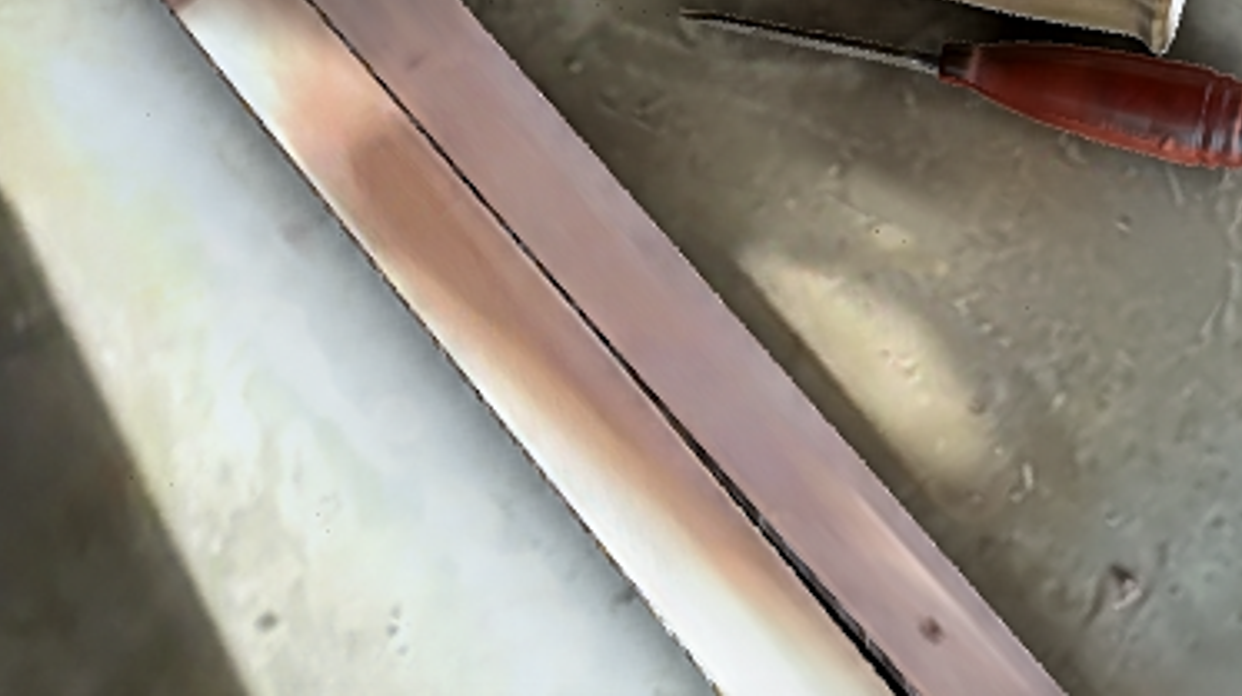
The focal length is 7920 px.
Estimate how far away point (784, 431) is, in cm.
253.6
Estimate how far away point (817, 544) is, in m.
2.53
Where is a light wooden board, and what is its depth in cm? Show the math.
Location: (314, 101)
Edge pixels: (436, 342), (532, 263)
Size in pixels = sqrt((532 - 436)^2 + (342 - 263)^2) = 124 px
Physical size: about 4.0 cm
Depth = focal length * physical size / size in pixels = 7920 * 4.0 / 124 = 255.5 cm
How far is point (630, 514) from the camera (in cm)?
253.5
